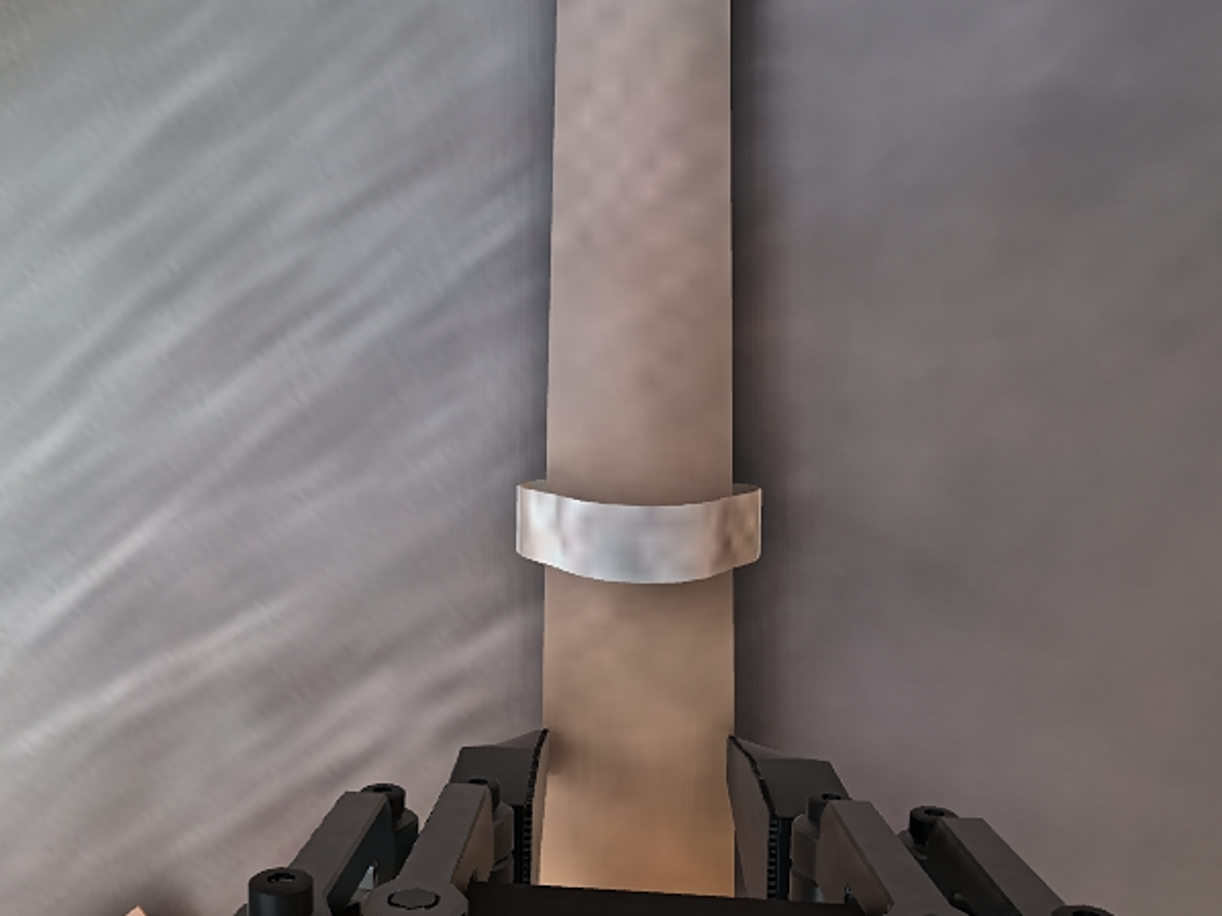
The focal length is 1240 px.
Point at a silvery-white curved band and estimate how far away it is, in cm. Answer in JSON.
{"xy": [611, 527], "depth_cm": 20.1}
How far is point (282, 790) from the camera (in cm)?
25.2
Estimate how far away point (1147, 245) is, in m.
0.231
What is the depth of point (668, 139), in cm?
22.3
